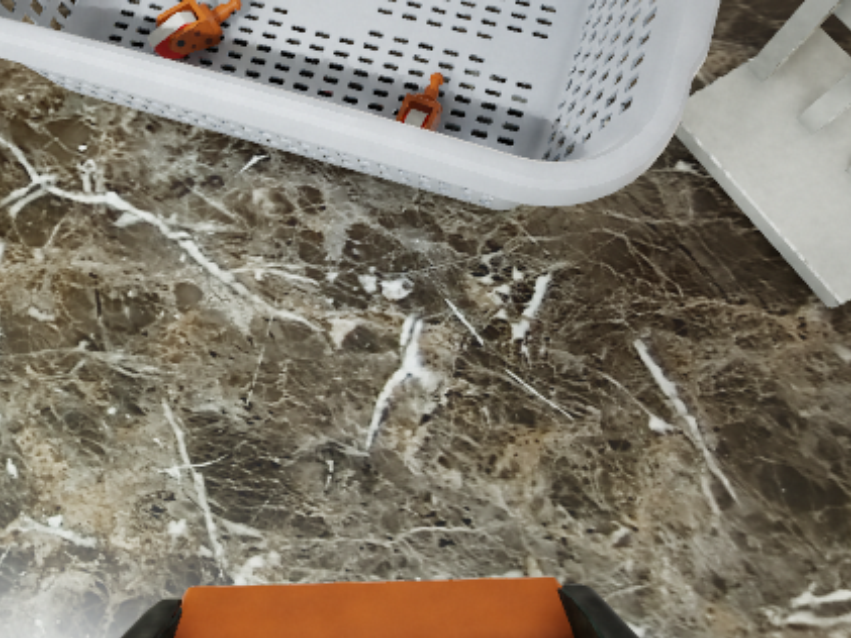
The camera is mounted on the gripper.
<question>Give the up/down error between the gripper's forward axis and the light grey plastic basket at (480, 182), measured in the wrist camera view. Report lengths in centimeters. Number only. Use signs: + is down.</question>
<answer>-4.3</answer>
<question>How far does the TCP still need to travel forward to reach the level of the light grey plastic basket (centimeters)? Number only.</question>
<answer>14.1</answer>
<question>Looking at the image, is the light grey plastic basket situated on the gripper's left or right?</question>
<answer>right</answer>
